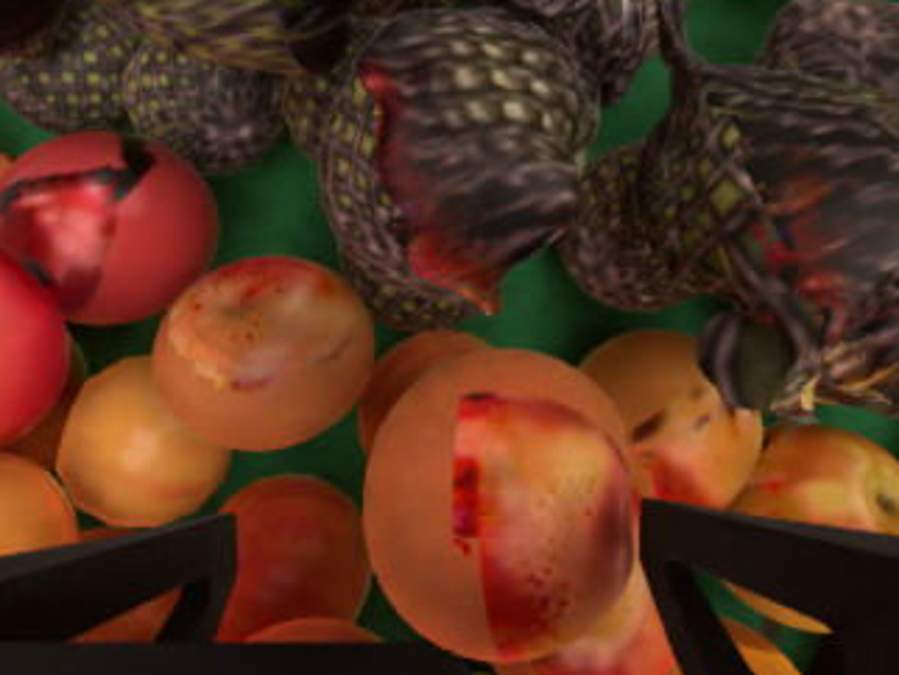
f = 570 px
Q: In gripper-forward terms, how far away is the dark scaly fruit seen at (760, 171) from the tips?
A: 19 mm
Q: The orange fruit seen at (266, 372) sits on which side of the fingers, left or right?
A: Left
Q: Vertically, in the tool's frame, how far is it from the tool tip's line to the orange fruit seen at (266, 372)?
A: 19 mm up
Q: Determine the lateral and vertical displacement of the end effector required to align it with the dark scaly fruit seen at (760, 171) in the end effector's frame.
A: 77 mm to the right, 81 mm up
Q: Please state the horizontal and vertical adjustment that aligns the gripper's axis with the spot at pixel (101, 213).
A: 113 mm to the left, 72 mm up
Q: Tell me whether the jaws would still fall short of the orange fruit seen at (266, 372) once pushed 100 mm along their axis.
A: No
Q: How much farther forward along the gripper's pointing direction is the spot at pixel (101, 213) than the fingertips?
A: 74 mm
